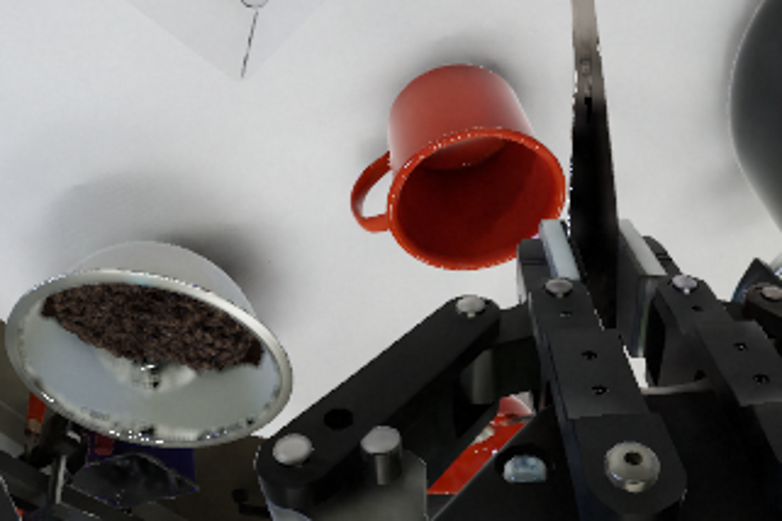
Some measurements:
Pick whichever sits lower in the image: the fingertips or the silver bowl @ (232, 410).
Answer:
The silver bowl @ (232, 410)
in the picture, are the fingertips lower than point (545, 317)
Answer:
No
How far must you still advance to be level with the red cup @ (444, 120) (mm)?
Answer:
Approx. 141 millimetres
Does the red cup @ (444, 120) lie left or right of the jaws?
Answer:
Left
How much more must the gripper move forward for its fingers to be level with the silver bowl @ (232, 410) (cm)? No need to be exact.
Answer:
Approx. 19 centimetres
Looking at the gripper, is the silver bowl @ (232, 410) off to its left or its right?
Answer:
Left
